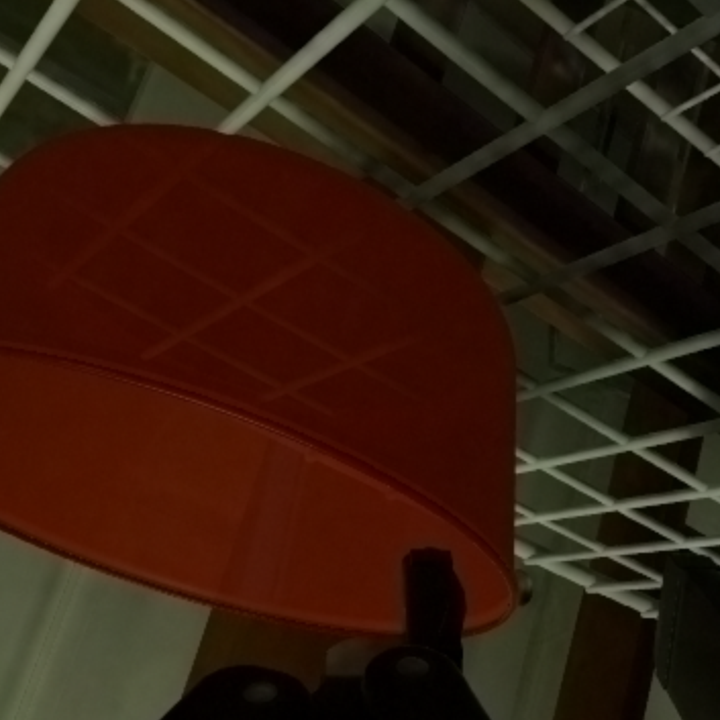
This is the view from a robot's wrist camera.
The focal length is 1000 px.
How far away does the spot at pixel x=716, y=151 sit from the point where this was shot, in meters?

Approximately 0.397 m.

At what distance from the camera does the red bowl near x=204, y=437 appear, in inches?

Approximately 9.2 in.

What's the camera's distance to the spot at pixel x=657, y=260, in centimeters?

Approximately 67.7 cm.

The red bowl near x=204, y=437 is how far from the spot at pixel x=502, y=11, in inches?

Approximately 65.7 in.

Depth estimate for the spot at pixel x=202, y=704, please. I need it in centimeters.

Approximately 11.0 cm.

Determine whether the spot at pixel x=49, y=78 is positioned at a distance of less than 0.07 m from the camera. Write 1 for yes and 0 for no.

0

